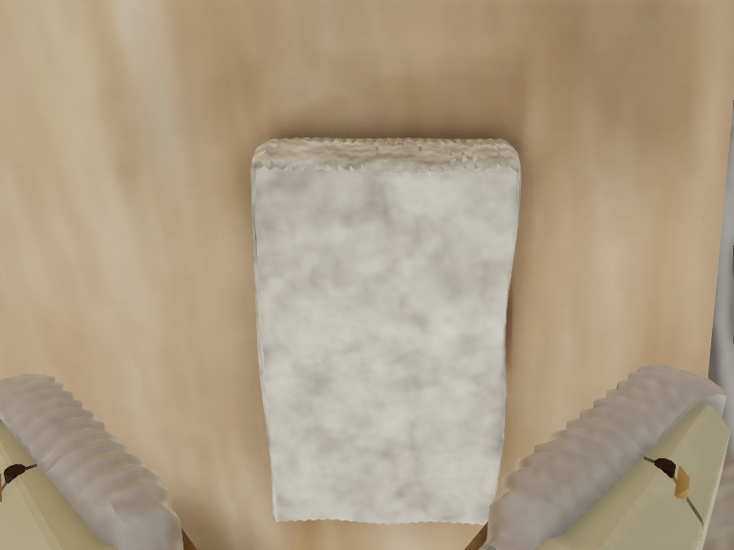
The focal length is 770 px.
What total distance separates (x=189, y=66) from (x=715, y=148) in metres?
0.14

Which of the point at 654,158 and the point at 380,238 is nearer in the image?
the point at 380,238

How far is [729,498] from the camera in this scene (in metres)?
0.81

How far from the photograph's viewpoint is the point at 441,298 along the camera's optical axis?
195 millimetres

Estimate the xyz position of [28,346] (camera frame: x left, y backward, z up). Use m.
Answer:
(0.103, -0.234, -0.022)

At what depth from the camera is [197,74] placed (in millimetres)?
202

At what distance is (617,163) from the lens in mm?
210

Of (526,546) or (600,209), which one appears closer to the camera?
(526,546)

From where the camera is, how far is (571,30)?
0.647 feet

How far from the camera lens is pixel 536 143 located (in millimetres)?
208

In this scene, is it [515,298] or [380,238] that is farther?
[515,298]

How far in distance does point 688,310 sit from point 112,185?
170mm

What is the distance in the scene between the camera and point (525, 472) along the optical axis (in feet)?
0.34

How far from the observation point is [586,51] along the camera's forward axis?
199 mm

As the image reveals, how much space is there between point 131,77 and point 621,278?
147 millimetres

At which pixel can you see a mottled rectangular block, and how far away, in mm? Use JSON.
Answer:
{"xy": [425, 253], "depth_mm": 191}

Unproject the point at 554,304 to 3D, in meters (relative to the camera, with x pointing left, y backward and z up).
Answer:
(-0.055, -0.227, -0.009)

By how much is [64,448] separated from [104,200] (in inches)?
4.35
